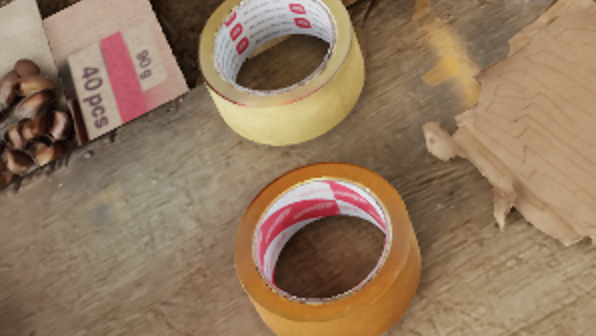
Between the pale yellow tape roll at pixel <325, 19> and the orange-brown tape roll at pixel <397, 287>, how far is it, in cm? A rough figure will do.
Answer:
~20 centimeters
How far does the orange-brown tape roll at pixel <397, 287> lie from the point of view of this shot, in cm? A rough figure will do.
Answer:
~78 centimeters
Say the depth of the pale yellow tape roll at pixel <325, 19>. [cm] A rough figure will do.
Answer:
~89 centimeters
How far from the surface at <459, 219> is the surface at <163, 207>, in cm? A rough figure will do.
Answer:
~19 centimeters
